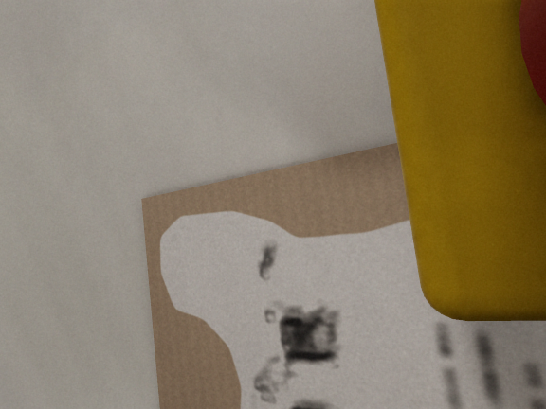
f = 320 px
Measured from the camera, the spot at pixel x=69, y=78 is 9.7 inches away.
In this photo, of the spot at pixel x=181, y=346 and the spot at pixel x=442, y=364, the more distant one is the spot at pixel x=181, y=346.
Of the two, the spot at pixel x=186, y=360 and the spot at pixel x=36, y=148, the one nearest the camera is the spot at pixel x=186, y=360.
